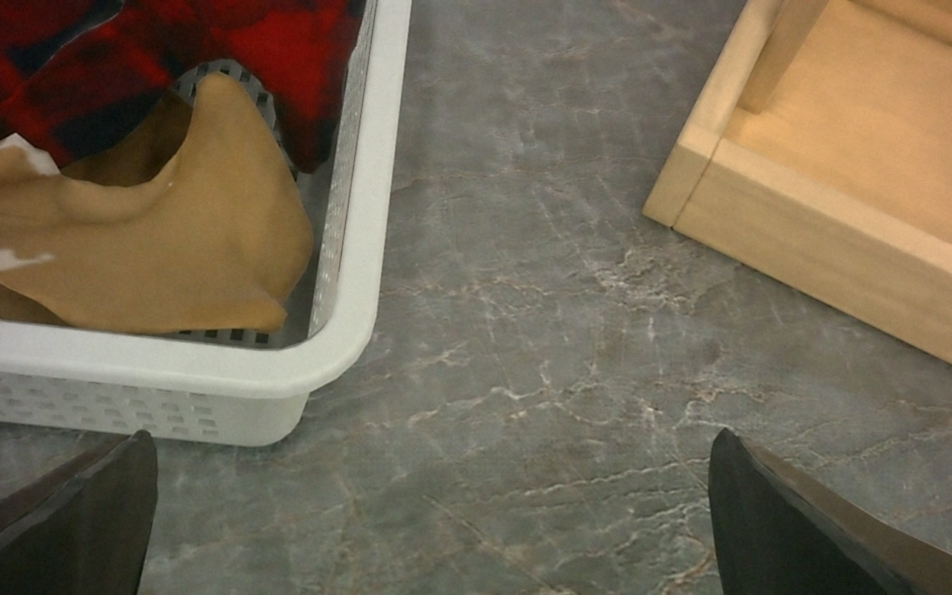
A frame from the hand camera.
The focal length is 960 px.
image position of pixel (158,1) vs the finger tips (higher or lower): higher
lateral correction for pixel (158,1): left
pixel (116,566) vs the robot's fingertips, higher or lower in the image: lower
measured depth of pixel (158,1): 11 in
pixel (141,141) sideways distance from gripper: 5 in left
